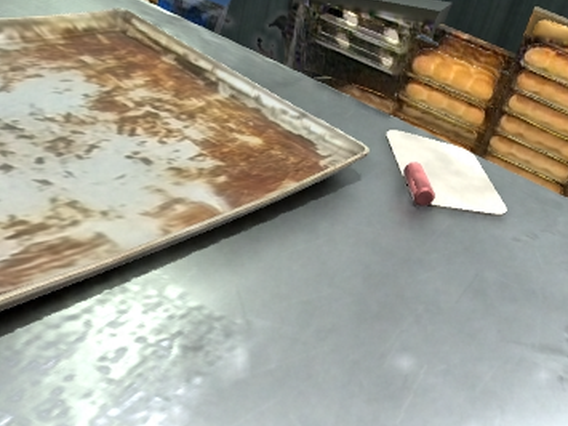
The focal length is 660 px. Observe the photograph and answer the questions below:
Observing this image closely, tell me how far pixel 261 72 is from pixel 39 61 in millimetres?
224

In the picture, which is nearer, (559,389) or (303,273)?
(559,389)

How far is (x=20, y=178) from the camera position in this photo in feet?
1.506

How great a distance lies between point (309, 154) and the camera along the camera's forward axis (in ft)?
1.909

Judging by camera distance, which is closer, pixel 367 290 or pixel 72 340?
pixel 72 340

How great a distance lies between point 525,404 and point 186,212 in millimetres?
255

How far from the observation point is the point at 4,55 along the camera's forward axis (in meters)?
0.617

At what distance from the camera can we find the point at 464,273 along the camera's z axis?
48.5 cm

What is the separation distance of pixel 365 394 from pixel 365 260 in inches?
5.35

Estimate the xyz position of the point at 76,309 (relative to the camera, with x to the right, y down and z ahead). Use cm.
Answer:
(-10.5, 5.1, 36.6)

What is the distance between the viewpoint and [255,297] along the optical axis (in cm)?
40.6

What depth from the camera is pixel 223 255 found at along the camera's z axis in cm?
43.7

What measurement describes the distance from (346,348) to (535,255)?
0.783ft

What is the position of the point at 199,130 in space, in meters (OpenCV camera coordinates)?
(-0.066, -0.066, 0.578)

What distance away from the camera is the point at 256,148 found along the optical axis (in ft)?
1.880

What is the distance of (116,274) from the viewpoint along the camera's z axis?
0.398 meters

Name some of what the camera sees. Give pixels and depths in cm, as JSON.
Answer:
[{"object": "flat white sheet", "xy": [424, 157], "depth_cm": 65.3}]

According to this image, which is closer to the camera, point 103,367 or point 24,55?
point 103,367
